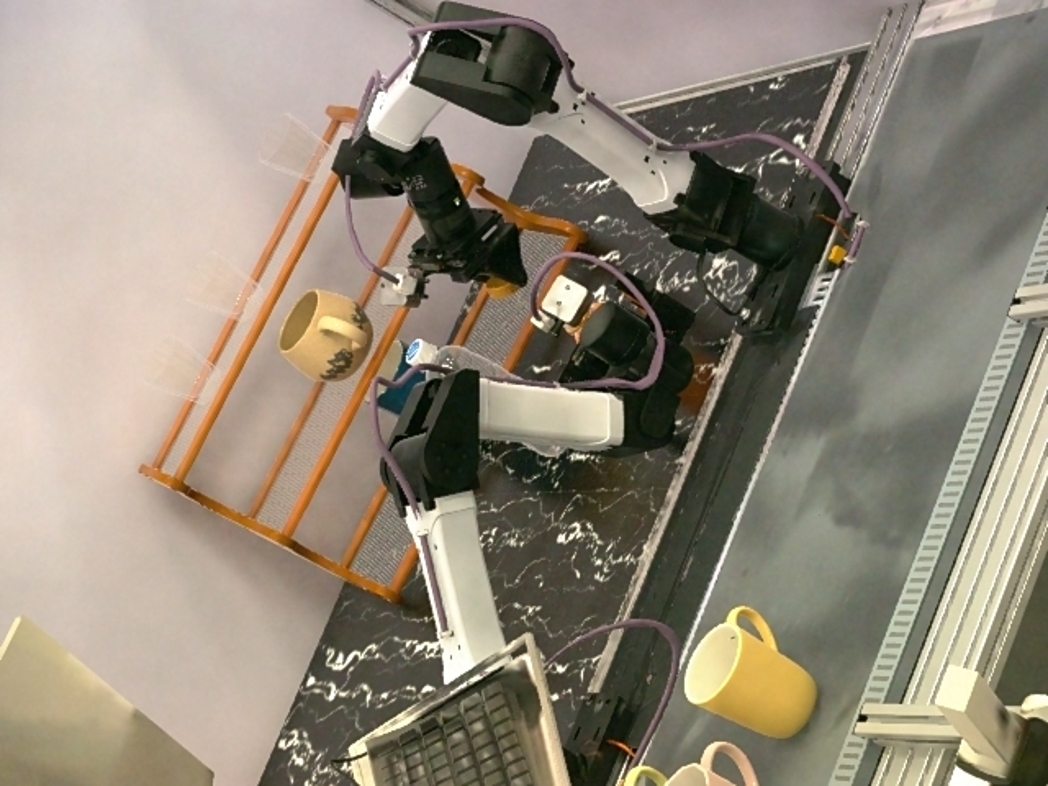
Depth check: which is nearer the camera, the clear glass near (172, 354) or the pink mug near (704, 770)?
The pink mug.

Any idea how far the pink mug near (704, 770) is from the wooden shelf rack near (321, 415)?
Approximately 116 centimeters.

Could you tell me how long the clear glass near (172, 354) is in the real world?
Approximately 9 centimeters.

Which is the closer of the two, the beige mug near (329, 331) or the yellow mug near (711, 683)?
The yellow mug.

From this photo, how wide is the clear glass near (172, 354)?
Approximately 5 centimeters.

